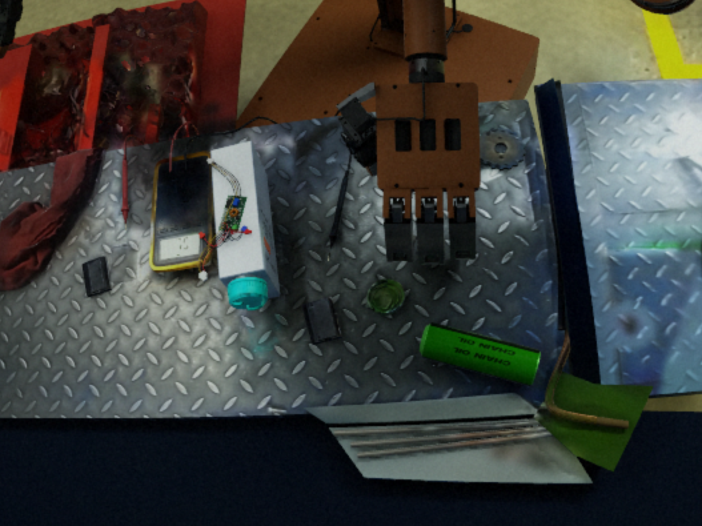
How far does the dark red cloth at (17, 235) lie from the point of view of this shot?
Answer: 100.5 cm.
Report the depth value at the loose metal rods at (522, 434).
Answer: 78.6 cm.
Where along the depth axis is the metal tray at (452, 465), counting from the camera?
Answer: 79.2 cm.
Checking: how far is the green cylinder at (517, 357) from my camera right now?
Answer: 78.7 cm.
Please tell me the depth of the white box at (255, 255) as seen from the camera.
Answer: 83.8 cm.
What's the distance from my viewpoint to the surface at (188, 304)?
Answer: 93.5 cm.
At what distance from the camera does the surface at (354, 501) appear?
Answer: 82.2 cm.
For this image, determine the depth of the surface at (223, 302).
Answer: 92.7 cm.
